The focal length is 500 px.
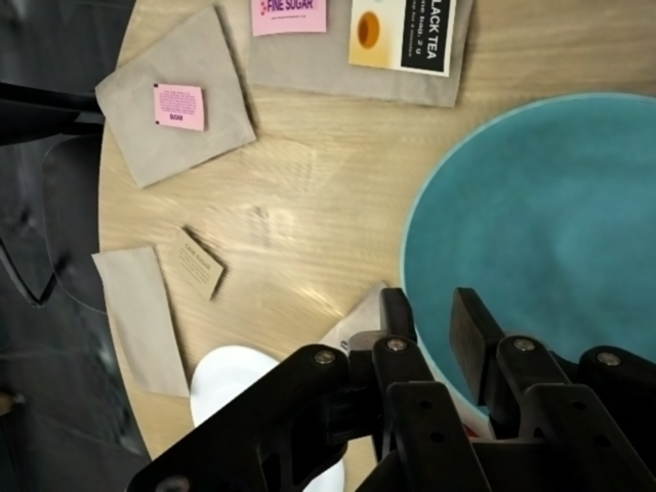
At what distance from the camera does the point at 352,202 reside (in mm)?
355

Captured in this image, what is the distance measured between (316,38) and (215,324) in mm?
275

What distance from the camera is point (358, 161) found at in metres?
0.34

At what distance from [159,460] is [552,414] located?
7.1 cm

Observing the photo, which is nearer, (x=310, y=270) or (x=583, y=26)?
(x=583, y=26)

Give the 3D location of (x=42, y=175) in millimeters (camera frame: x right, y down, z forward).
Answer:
(-586, -144, 1018)

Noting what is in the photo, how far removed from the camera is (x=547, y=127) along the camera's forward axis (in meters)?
0.24

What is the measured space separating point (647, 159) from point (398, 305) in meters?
0.17

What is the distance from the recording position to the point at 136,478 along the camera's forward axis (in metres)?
0.08

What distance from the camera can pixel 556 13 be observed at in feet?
0.85

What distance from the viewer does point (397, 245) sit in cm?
34.4

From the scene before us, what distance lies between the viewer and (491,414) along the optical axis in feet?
0.43

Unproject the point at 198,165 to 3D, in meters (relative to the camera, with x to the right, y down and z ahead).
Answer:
(-0.113, -0.070, 0.431)

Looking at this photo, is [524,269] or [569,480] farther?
[524,269]

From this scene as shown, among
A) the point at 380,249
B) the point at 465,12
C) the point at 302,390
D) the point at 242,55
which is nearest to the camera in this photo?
the point at 302,390

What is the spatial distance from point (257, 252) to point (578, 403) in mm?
344

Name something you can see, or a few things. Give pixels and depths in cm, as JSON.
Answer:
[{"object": "beige paper", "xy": [137, 269], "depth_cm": 51.4}, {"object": "pink paper sugar packet", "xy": [185, 105], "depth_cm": 41.0}, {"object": "small tan packet", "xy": [205, 281], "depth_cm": 45.8}]

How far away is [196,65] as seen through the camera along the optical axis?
39.7cm
